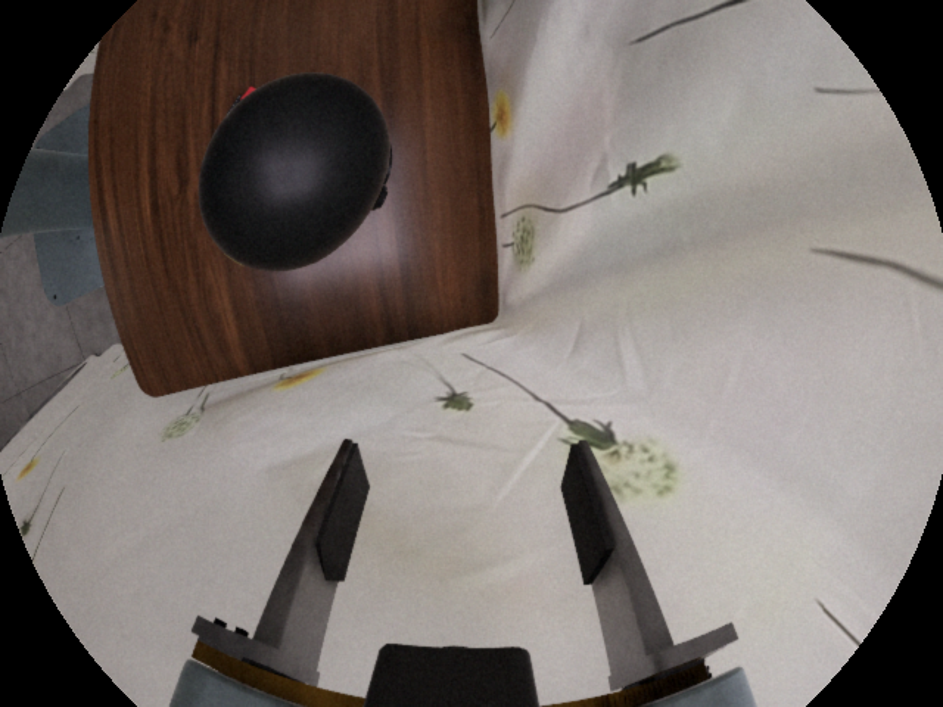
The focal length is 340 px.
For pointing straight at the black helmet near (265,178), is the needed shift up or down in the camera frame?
up
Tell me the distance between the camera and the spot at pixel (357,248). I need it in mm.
408
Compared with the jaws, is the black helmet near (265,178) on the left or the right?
left
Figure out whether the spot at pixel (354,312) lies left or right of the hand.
left
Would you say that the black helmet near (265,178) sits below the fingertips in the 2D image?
no
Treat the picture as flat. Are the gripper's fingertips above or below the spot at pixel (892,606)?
above
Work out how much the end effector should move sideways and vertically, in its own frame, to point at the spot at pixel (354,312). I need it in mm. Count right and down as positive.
-158, 42
